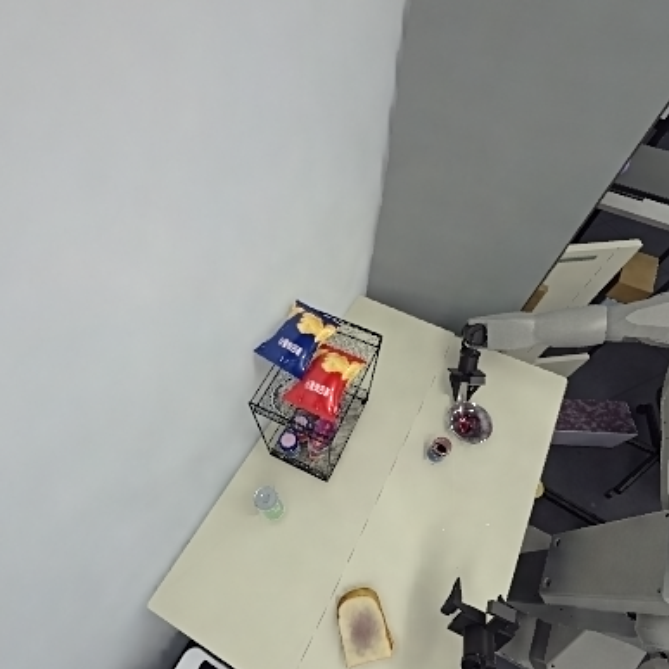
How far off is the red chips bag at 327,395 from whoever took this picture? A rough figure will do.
around 76 cm

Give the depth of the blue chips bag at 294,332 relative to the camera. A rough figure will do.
around 83 cm

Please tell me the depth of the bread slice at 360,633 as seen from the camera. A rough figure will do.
around 69 cm

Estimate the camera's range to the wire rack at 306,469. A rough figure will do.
around 98 cm

